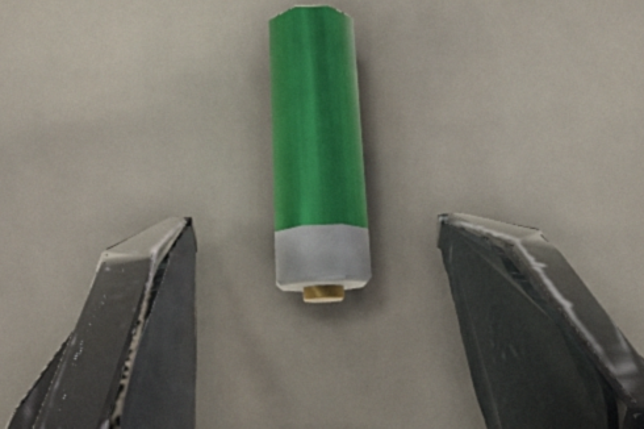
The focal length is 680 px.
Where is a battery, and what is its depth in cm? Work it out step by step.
Position in the image: (334, 212)
Opposite edges: (312, 5), (324, 301)
Apparent size = sqrt((324 - 312)**2 + (301 - 5)**2) = 296 px
Real size ~ 4.6 cm
Distance = focal length * real size / apparent size = 680 * 4.6 / 296 = 10.6 cm
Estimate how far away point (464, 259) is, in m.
0.094
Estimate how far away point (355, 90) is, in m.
0.109
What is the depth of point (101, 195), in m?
0.114
